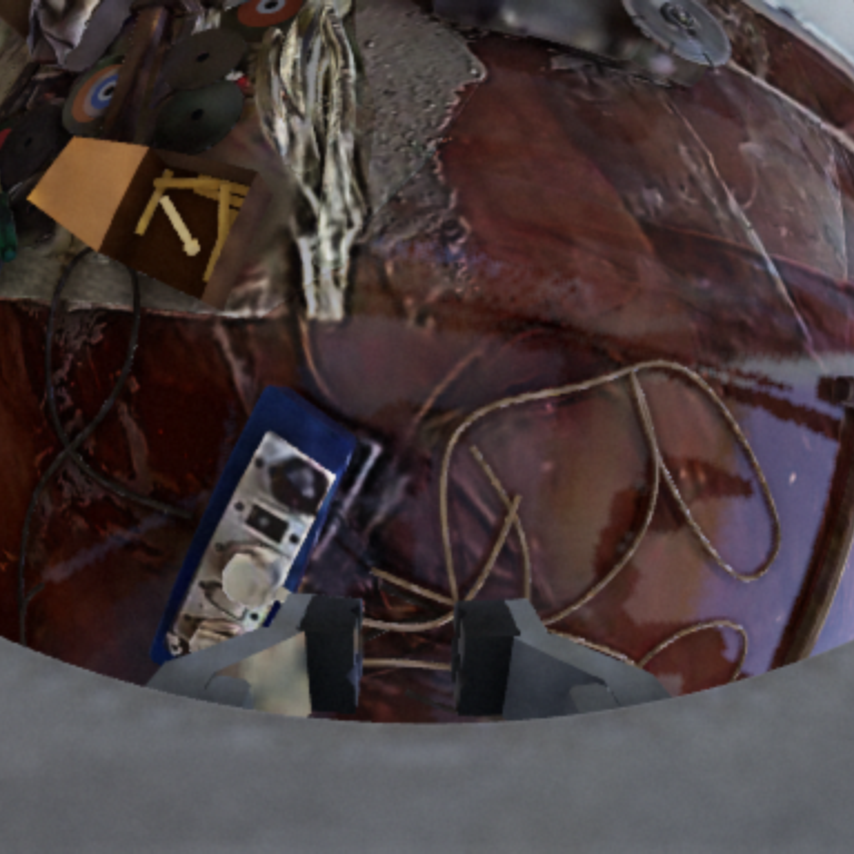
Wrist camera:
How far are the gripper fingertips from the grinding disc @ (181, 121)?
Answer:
approximately 17 inches
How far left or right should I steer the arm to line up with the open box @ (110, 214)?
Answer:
left: 9 inches
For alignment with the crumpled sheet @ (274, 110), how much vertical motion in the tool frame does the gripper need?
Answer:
up: 11 inches
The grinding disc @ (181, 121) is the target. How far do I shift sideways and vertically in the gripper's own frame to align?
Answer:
left: 8 inches, up: 12 inches
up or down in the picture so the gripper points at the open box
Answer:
up
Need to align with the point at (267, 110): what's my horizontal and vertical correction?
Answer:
left: 5 inches, up: 11 inches
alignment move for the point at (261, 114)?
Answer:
left: 5 inches, up: 11 inches
